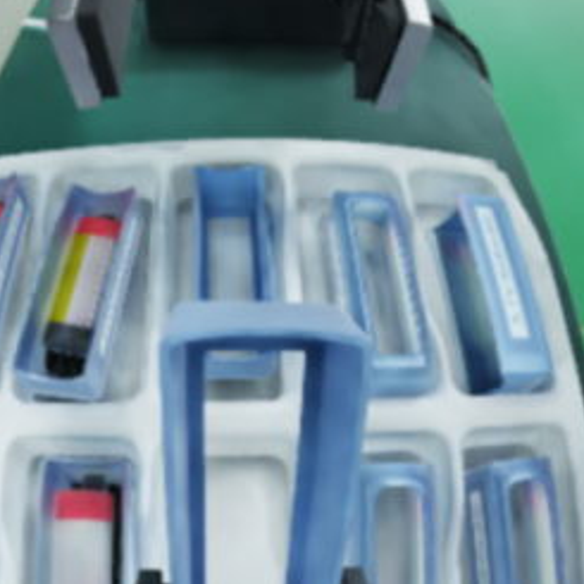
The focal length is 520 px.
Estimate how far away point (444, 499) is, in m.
0.154
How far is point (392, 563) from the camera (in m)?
0.160
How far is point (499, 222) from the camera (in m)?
0.179
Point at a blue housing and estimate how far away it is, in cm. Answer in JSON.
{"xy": [327, 496], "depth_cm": 8.1}
